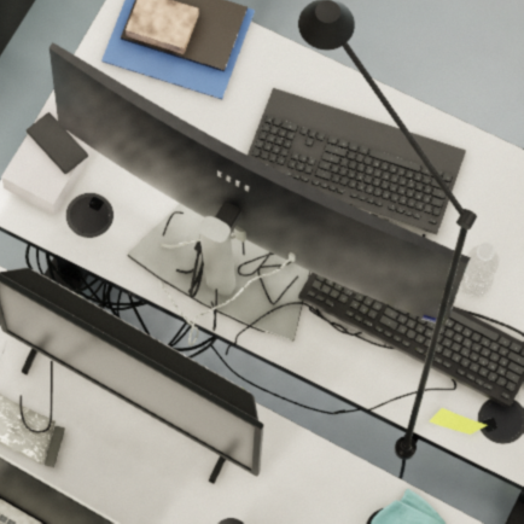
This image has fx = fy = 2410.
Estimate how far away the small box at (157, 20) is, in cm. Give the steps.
Physical size ≈ 12.2 cm
Edge pixels: (132, 13), (191, 31)
Size in the image = √((191 - 132)² + (31 - 13)²) = 62 px
Distance from the camera = focal length × physical size / size in the image = 2410 × 12.2 / 62 = 474.2 cm
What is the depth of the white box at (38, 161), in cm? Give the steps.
Physical size ≈ 12.7 cm
Edge pixels: (18, 149), (74, 183)
Size in the image = √((74 - 18)² + (183 - 149)²) = 66 px
Distance from the camera = focal length × physical size / size in the image = 2410 × 12.7 / 66 = 463.7 cm
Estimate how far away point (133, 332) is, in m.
4.18
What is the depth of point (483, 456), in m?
4.45
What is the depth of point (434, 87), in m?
5.54
